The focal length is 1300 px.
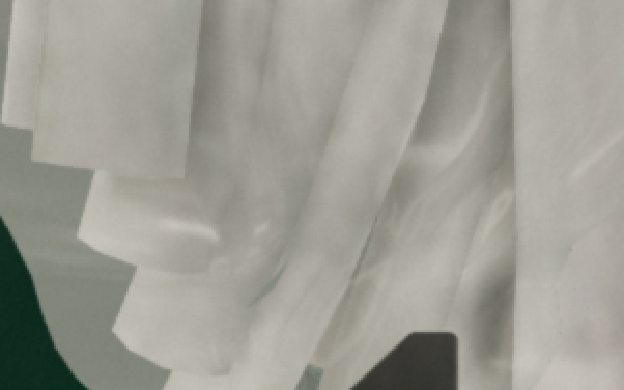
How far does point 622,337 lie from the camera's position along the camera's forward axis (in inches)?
4.56

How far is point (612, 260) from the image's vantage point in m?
0.113

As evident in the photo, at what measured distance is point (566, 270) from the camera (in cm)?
11.4

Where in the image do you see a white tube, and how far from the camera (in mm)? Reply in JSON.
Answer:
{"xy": [606, 276], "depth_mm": 114}

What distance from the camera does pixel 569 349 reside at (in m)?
0.116

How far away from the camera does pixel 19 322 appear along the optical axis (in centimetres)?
18.8
